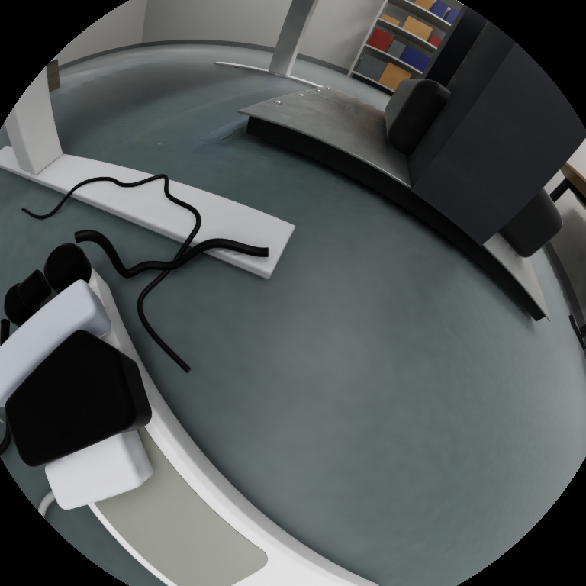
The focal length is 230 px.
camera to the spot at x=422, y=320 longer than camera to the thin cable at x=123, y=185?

Yes.

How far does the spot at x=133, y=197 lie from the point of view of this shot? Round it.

Approximately 16 cm.

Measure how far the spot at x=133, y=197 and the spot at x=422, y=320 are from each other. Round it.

Approximately 30 cm.

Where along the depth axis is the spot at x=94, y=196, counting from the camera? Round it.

Approximately 15 cm.

